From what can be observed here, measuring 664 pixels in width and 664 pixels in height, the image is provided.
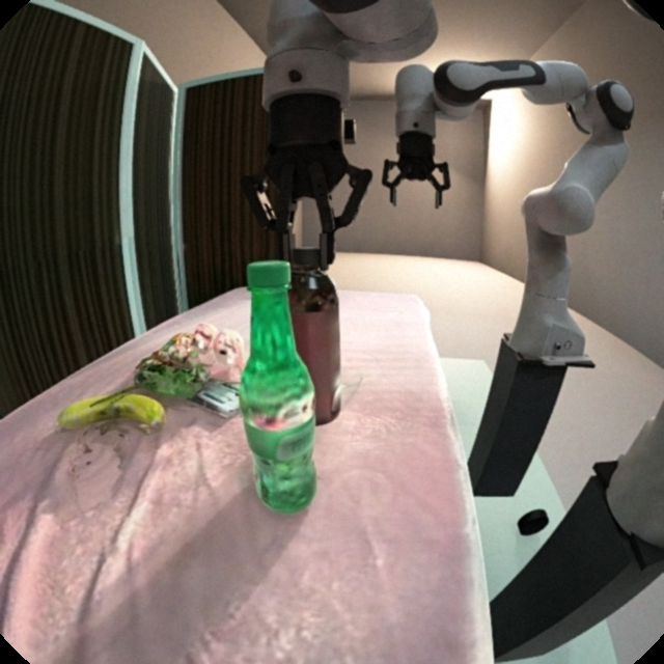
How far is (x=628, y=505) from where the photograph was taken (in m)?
0.182

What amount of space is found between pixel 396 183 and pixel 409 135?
109mm

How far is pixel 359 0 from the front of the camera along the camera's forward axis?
12.7 cm

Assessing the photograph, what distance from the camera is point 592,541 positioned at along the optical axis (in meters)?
0.214

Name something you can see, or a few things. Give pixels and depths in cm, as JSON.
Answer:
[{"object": "green soda bottle", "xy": [266, 388], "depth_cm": 21.5}, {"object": "flower bouquet", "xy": [217, 342], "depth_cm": 46.8}, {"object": "yellow banana", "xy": [74, 412], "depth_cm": 33.3}]

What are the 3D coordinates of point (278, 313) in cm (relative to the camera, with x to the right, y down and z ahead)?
(-3.7, -1.3, 21.2)

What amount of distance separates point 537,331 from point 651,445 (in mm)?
428

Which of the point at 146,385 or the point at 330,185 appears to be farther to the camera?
the point at 146,385

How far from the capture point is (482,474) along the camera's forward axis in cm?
71.5

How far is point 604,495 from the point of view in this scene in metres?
0.230

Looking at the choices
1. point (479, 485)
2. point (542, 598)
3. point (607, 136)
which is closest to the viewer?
point (542, 598)

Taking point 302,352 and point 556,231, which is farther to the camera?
point 556,231

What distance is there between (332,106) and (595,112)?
67.6 cm

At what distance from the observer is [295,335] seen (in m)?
0.297

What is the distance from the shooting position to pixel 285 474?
0.241 meters

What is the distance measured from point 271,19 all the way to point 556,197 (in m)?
0.553

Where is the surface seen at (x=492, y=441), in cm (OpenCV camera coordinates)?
(41.0, 28.0, 68.4)

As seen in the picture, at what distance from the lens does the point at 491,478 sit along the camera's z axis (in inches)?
28.12
